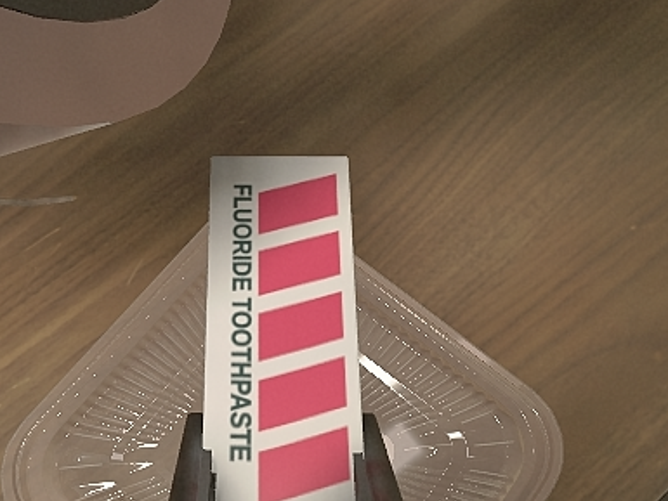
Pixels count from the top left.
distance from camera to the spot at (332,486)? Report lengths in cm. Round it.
Looks like 11 cm.
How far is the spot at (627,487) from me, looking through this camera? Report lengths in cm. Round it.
It's roughly 25 cm from the lens.
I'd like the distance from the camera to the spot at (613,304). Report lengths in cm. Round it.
I'd say 28 cm.
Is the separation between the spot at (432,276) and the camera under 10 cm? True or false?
False
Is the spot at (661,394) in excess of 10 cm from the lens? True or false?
True
